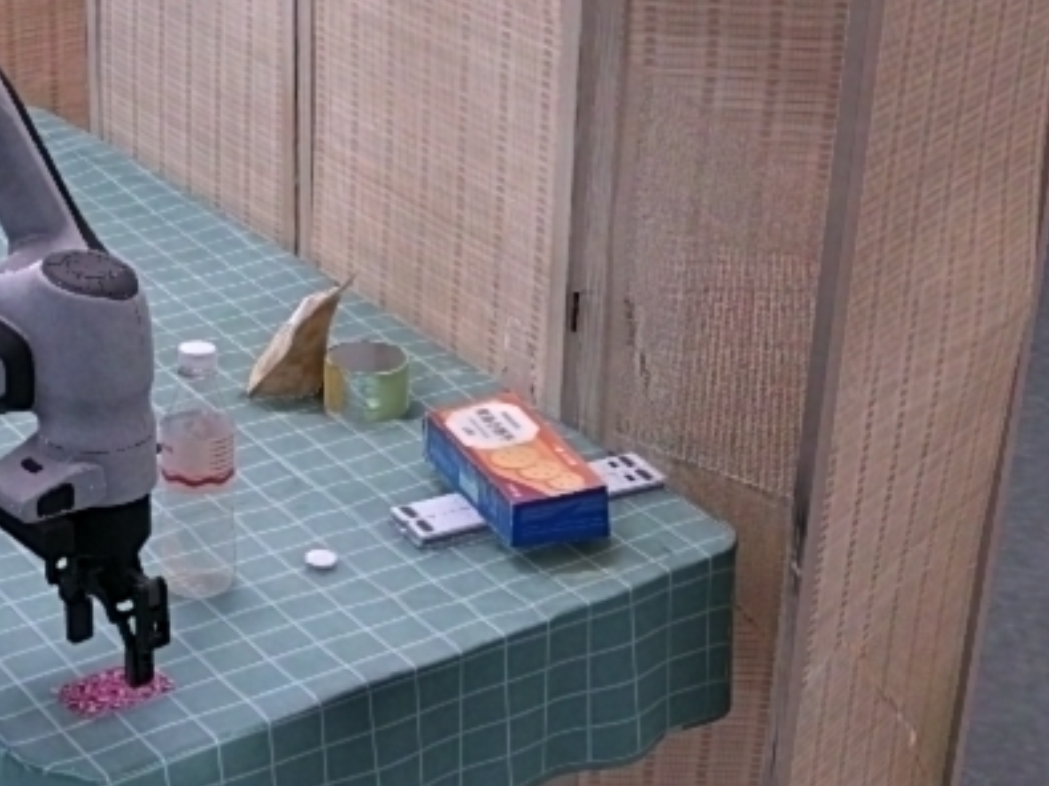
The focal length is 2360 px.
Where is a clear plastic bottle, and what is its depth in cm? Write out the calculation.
Location: (195, 558)
Edge pixels: (197, 380), (197, 597)
Apparent span = 597 - 380 = 217 px
True span ≈ 19.2 cm
Distance from the camera = focal length × true span / apparent span = 2360 × 19.2 / 217 = 208.8 cm
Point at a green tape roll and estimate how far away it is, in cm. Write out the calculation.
Location: (362, 365)
Edge pixels: (323, 381), (408, 381)
Apparent span = 408 - 323 = 85 px
True span ≈ 8.3 cm
Distance from the camera = focal length × true span / apparent span = 2360 × 8.3 / 85 = 230.4 cm
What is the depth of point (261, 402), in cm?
237.1
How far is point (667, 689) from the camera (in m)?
2.18
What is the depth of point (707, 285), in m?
2.33
